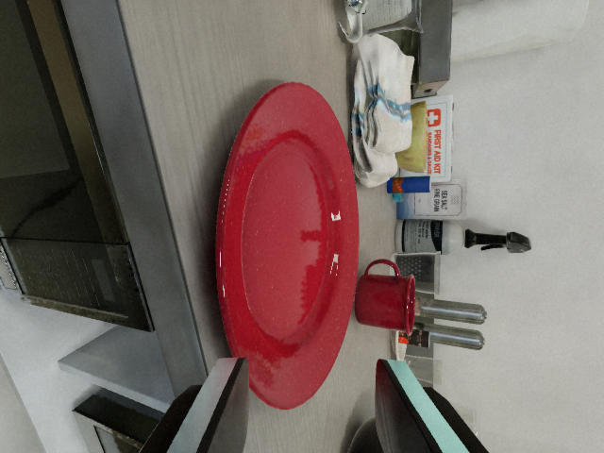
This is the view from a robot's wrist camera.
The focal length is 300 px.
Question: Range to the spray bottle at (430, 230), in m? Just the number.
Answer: 0.765

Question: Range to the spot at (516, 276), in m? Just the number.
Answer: 0.822

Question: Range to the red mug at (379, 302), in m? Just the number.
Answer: 0.437

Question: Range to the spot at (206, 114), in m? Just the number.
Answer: 0.173

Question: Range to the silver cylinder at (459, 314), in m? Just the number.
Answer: 0.773

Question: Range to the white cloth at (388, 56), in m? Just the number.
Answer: 0.392

